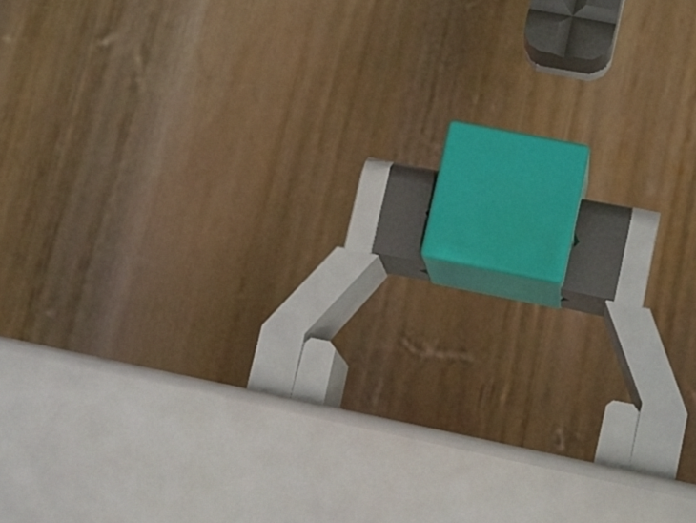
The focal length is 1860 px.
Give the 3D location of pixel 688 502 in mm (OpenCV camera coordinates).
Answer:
(56, 39, 305)

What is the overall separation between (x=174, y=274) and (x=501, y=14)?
0.126 meters

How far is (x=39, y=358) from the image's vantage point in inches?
12.71

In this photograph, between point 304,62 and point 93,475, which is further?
point 304,62

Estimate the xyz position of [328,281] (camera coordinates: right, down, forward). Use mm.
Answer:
(-3, 3, 328)

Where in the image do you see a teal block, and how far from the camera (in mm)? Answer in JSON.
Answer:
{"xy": [517, 185], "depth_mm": 323}

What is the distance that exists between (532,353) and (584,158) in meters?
0.223

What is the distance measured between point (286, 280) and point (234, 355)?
2.7 cm

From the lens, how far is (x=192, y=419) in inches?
12.46

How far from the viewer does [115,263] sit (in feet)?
1.837

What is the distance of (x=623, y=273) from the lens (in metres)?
0.323

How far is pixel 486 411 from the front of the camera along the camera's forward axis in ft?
1.768

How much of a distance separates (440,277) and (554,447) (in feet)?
0.682

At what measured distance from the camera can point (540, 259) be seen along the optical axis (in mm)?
320

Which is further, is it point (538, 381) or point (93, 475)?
point (538, 381)

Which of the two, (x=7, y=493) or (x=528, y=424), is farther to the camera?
(x=528, y=424)

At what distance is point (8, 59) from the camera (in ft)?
1.892

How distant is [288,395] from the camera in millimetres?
324
